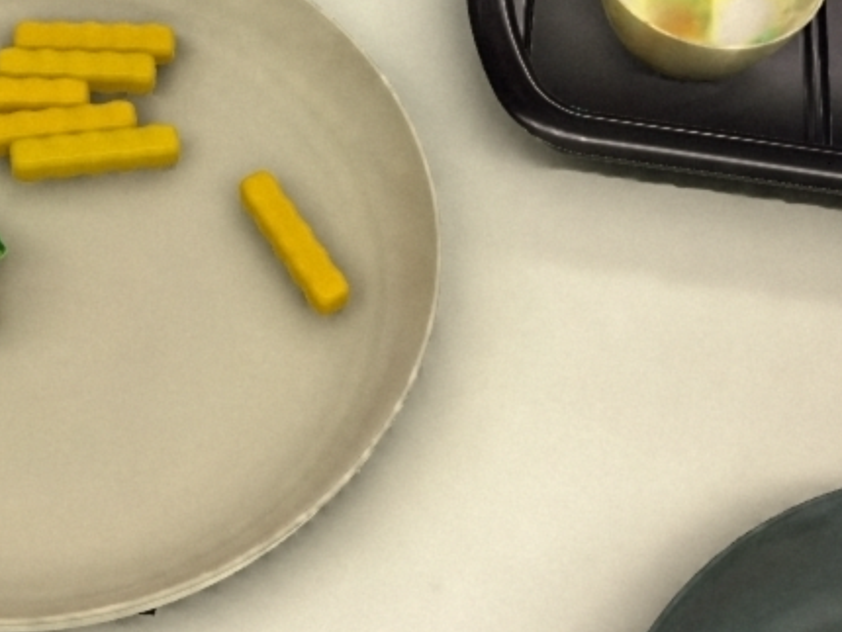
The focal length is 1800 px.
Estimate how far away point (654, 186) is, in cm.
61.1
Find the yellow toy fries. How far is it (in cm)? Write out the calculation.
Pixel: (161, 47)
Edges: (14, 39), (174, 44)
Size in pixels = √((174 - 14)² + (44 - 39)²) = 160 px
Actual size ≈ 5.3 cm
Depth = focal length · actual size / size in pixels = 1800 · 5.3 / 160 = 59.6 cm
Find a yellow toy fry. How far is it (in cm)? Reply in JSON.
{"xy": [28, 90], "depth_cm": 59.1}
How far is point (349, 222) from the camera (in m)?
0.58
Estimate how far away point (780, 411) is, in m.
0.57
